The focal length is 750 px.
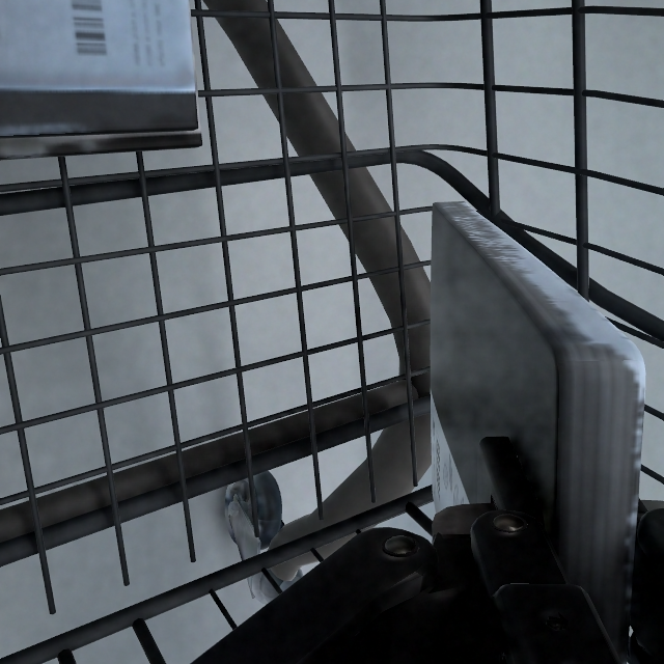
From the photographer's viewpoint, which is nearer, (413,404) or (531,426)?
(531,426)

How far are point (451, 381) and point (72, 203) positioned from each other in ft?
0.469

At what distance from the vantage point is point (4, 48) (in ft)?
0.695

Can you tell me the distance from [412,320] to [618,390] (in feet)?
0.867

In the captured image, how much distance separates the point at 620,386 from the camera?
0.111m

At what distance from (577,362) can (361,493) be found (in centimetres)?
38.2

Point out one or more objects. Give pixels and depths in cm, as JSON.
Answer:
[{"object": "black shopping cart", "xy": [253, 510], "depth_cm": 32.4}]

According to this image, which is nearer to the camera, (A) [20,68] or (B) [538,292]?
(B) [538,292]

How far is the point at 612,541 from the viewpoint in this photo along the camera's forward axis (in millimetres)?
119

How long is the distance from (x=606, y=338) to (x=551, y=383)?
0.011 metres

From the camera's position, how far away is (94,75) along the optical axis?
0.744 ft

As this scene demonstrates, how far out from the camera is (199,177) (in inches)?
11.35

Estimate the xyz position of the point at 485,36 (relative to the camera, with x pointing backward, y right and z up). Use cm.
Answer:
(-30.2, 6.2, 11.9)

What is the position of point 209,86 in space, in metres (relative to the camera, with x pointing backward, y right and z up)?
(-0.274, -0.045, 0.090)

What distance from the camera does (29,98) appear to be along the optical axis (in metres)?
0.218

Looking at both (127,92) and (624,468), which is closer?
(624,468)

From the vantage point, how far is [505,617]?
9.2cm

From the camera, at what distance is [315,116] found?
38.4cm
